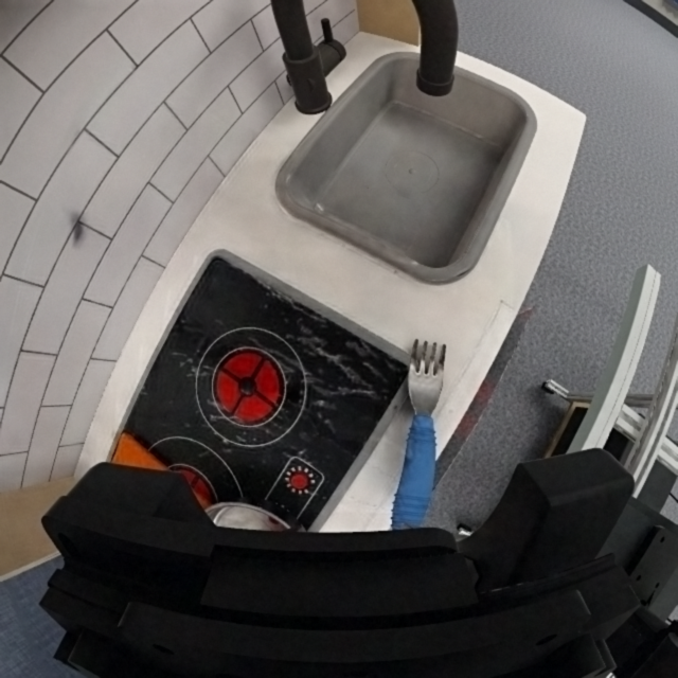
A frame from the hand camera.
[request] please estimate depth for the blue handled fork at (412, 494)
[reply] 19 cm
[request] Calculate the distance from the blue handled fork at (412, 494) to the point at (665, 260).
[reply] 131 cm
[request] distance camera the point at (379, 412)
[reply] 24 cm
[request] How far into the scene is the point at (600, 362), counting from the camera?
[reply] 80 cm
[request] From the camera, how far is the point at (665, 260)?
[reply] 80 cm
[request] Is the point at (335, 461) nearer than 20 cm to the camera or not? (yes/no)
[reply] no
